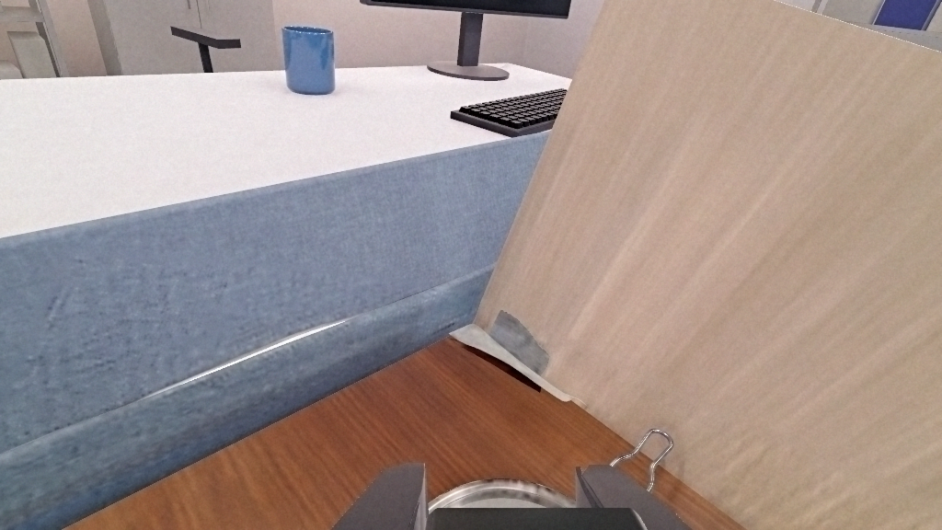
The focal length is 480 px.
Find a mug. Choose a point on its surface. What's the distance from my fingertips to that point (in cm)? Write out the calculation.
Where the fingertips would meet: at (499, 496), depth ≈ 13.0 cm
Mug: at (298, 47), depth ≈ 74.8 cm
Forward = object depth - fingertip depth = 74.8 - 13.0 = 61.8 cm
Right of the fingertips ≈ -27.9 cm
Down from the fingertips ≈ -40.6 cm
Total distance = sqrt(forward^2 + right^2 + down^2) = sqrt(61.8^2 + (-27.9)^2 + (-40.6)^2) = 79.0 cm
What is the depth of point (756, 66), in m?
0.17
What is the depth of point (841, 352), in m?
0.18
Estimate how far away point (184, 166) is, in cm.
48.3
